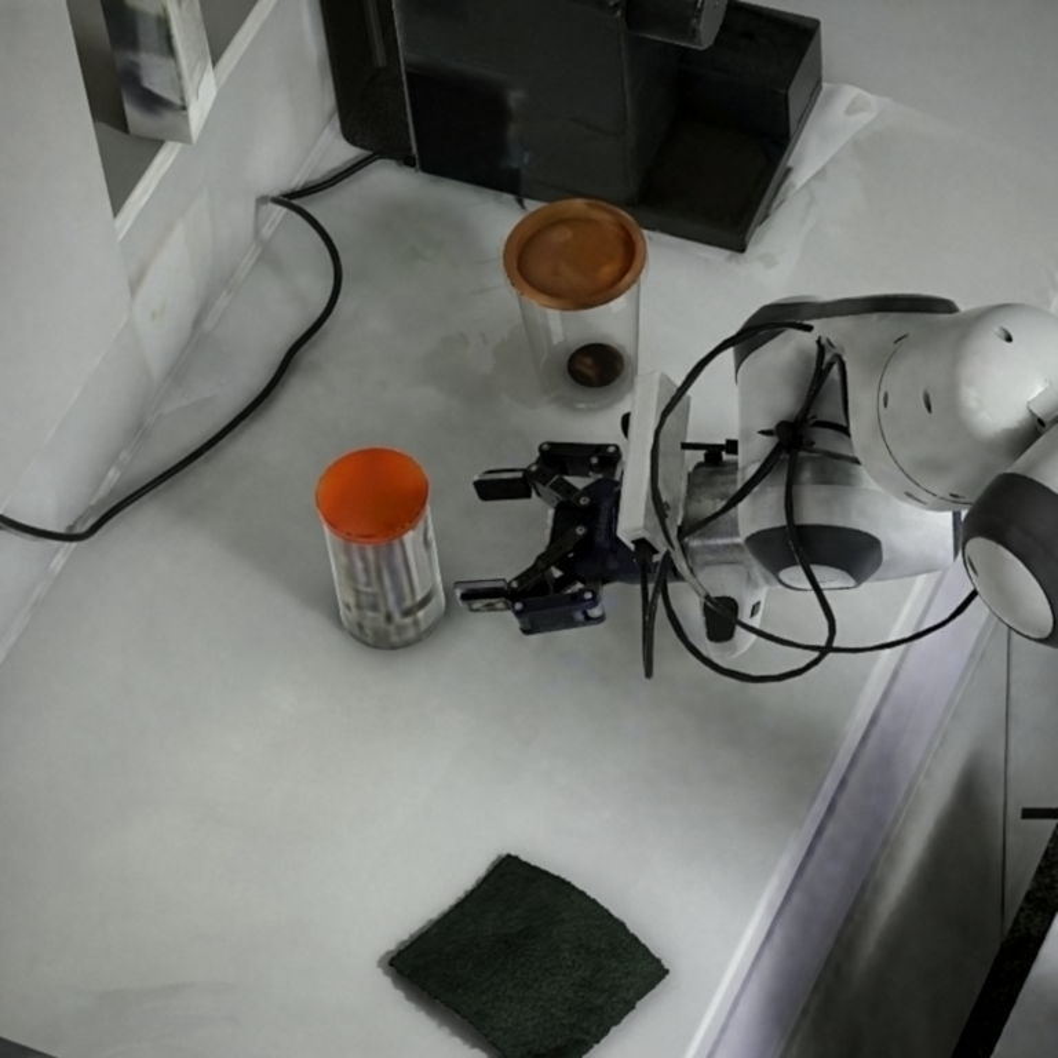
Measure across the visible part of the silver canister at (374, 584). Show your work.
Physical span: about 7.2 cm
Edges: (336, 591), (439, 573)
Apparent span = sqrt((439 - 336)^2 + (591 - 573)^2) = 105 px
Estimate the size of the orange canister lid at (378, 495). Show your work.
Physical span: about 7.6 cm
Edges: (315, 495), (428, 495)
Apparent span = 428 - 315 = 113 px
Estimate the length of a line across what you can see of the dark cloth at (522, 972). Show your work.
Physical span: about 11.8 cm
Edges: (472, 1026), (594, 898)
Apparent span = sqrt((594 - 472)^2 + (1026 - 898)^2) = 177 px
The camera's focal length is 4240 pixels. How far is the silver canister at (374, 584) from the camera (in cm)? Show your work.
Depth = focal length * physical span / apparent span = 4240 * 7.2 / 105 = 290.7 cm
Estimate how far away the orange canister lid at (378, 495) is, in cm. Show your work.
Depth = focal length * physical span / apparent span = 4240 * 7.6 / 113 = 285.2 cm
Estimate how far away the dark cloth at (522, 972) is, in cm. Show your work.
Depth = focal length * physical span / apparent span = 4240 * 11.8 / 177 = 282.7 cm
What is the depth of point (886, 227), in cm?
313.8
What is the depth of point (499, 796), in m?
2.86
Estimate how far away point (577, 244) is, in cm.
298.5
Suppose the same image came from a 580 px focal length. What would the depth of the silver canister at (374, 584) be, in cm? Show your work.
Depth = focal length * physical span / apparent span = 580 * 7.2 / 105 = 39.8 cm
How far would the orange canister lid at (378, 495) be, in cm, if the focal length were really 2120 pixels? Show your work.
Depth = focal length * physical span / apparent span = 2120 * 7.6 / 113 = 142.6 cm
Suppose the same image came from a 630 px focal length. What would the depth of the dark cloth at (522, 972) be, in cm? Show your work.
Depth = focal length * physical span / apparent span = 630 * 11.8 / 177 = 42.0 cm
